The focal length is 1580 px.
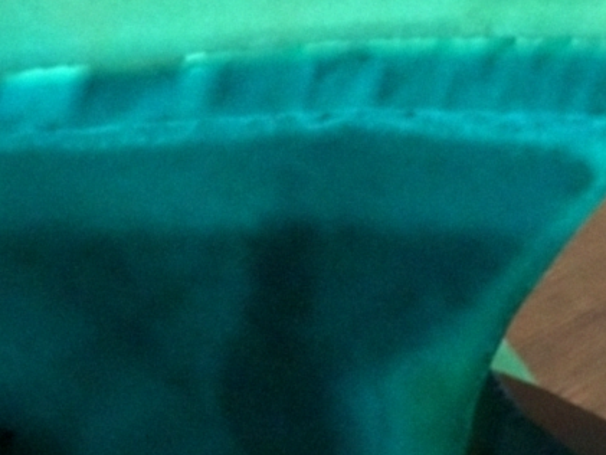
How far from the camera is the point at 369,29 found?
0.108m

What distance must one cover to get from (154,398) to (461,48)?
0.125 ft

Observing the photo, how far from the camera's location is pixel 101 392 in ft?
0.409

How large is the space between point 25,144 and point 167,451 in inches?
1.59

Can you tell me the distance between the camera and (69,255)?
110mm

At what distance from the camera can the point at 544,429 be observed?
130 millimetres

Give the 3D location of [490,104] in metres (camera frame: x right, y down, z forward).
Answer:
(0.012, -0.008, 0.107)

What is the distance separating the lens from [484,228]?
0.376 feet

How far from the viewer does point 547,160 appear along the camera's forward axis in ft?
0.363

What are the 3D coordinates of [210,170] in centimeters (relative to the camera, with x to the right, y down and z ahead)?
(-0.6, -0.4, 10.6)

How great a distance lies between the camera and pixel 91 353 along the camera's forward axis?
0.120 metres

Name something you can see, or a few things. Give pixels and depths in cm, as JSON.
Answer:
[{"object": "green sponge", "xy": [418, 36], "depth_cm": 10.9}]

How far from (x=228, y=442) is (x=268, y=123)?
3.8 centimetres

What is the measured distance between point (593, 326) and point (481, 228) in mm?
313

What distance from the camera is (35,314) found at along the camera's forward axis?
11.5cm
